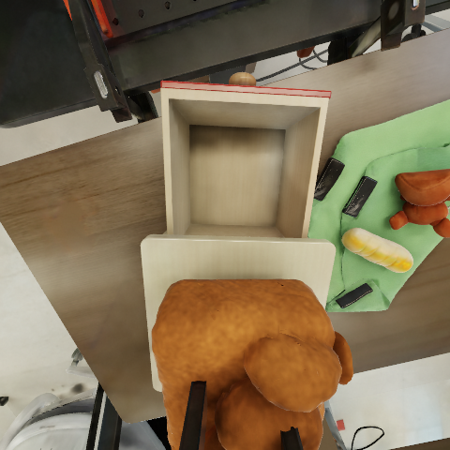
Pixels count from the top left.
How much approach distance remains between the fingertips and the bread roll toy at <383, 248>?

14.8 centimeters.

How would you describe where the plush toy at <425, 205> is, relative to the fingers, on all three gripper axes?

21.0 centimeters to the right / 7.2 centimeters up / 14.2 centimeters forward.

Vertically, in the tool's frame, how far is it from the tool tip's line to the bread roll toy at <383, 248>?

1.9 centimeters up.

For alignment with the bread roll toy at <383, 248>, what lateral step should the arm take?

18.0 centimeters to the right.

